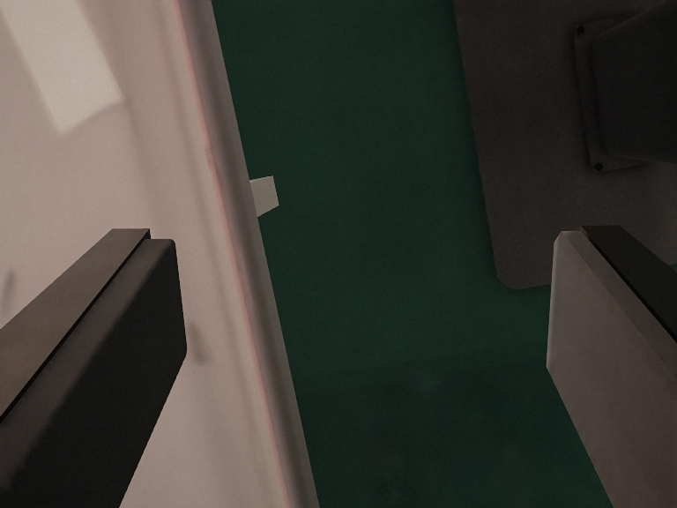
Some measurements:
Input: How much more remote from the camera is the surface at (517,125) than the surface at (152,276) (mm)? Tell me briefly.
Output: The gap is 882 mm.
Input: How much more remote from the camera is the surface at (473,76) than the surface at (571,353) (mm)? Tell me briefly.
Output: The gap is 875 mm.
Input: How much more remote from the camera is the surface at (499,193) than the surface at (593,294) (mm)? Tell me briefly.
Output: The gap is 905 mm.
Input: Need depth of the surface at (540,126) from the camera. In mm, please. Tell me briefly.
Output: Depth: 945 mm.
